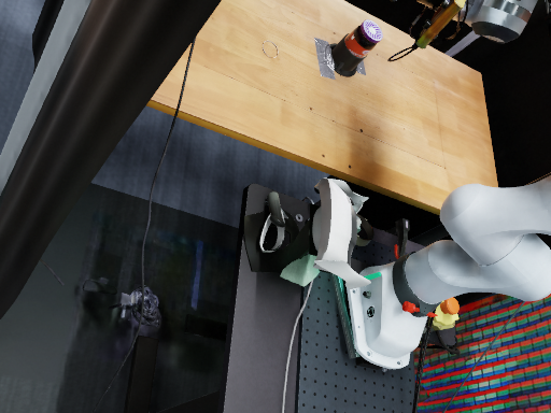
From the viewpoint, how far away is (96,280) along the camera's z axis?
6.529ft

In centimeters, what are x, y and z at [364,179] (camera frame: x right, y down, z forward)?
(22.3, -6.9, 156.1)

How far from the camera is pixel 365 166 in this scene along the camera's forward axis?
1582 mm

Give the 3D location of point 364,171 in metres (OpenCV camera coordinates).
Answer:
(0.224, -0.088, 1.572)

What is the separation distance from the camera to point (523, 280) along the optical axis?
1.085m

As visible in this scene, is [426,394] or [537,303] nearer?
[537,303]

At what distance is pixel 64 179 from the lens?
1190mm

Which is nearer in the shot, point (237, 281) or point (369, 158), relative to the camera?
point (237, 281)

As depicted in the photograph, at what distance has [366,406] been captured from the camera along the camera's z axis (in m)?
1.294

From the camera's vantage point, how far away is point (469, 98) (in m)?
1.971

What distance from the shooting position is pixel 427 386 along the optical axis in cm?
221.4

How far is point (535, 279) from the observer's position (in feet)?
3.549

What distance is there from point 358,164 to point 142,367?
0.891 metres

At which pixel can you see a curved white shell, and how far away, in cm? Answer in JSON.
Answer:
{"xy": [344, 228], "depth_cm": 117.2}

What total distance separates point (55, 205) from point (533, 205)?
88.9 centimetres

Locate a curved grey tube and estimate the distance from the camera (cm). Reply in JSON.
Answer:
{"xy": [272, 204], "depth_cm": 135.3}

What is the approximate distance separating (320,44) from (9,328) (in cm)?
119.6

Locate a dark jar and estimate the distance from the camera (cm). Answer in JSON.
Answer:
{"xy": [354, 42], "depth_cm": 160.6}

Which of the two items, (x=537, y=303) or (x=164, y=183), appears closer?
(x=537, y=303)

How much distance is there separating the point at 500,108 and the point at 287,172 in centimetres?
92.1
